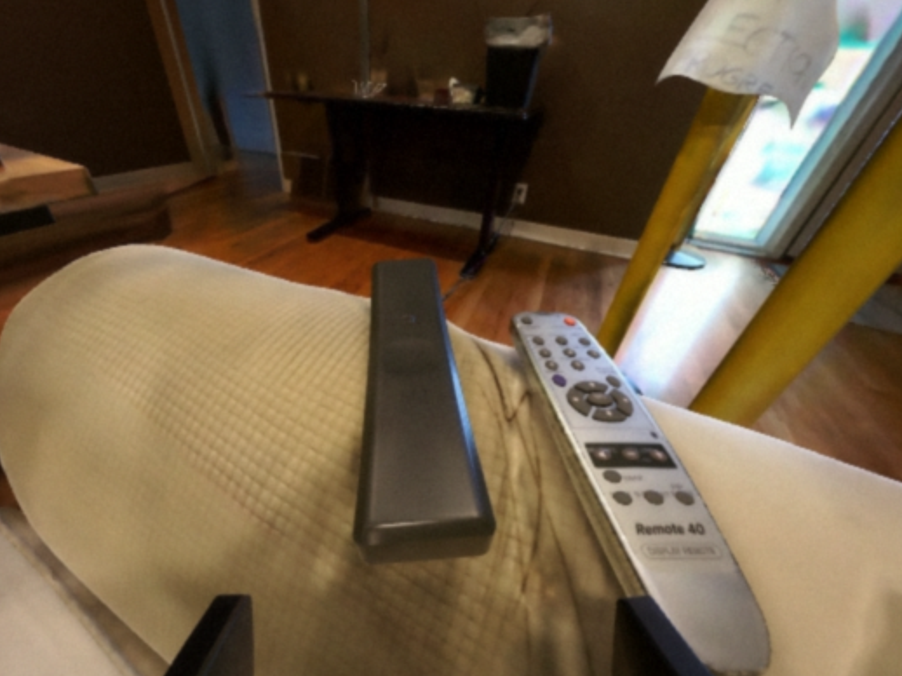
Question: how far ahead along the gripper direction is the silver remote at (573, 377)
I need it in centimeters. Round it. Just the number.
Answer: 9

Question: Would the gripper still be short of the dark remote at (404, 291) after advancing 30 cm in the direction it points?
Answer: no

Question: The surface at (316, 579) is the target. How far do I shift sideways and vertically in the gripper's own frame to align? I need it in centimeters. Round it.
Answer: 5 left; 7 down

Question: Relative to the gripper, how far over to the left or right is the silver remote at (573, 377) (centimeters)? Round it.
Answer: 8 right

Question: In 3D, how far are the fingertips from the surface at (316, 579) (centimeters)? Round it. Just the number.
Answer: 11

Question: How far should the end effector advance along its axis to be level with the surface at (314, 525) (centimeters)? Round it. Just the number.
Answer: 8

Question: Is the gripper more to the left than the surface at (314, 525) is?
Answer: no

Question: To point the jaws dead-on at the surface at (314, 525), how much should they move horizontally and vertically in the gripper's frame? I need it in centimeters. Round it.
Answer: 5 left; 5 down

